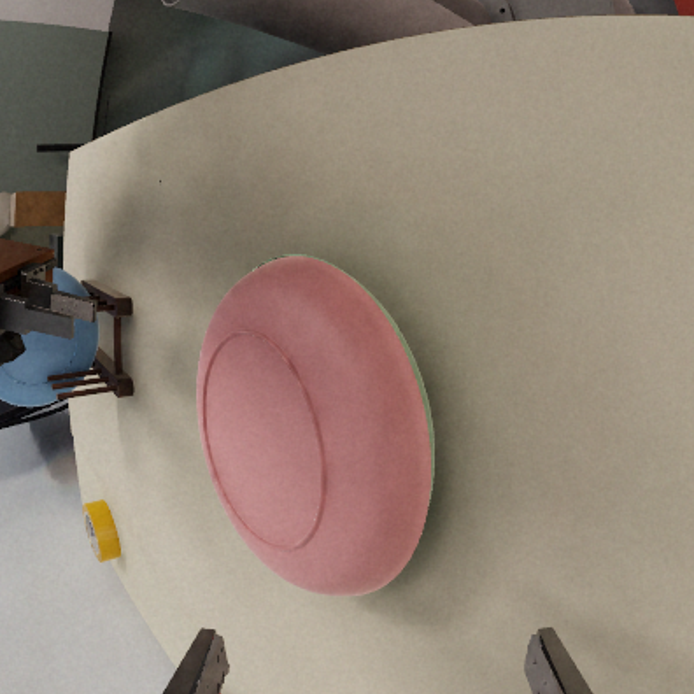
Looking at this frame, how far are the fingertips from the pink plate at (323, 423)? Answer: 10.8 centimeters
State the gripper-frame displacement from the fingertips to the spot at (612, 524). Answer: 9.5 centimeters to the right; 0.7 centimeters up; 5.9 centimeters forward
